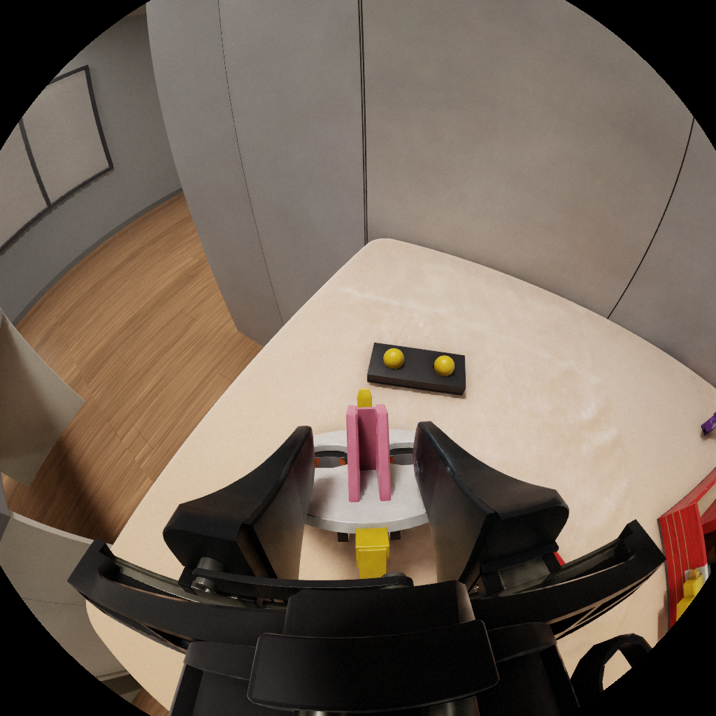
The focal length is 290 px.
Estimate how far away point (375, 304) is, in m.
0.31
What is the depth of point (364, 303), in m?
0.31
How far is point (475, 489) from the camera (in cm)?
6.2
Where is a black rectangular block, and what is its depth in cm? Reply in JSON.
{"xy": [418, 367], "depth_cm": 23.9}
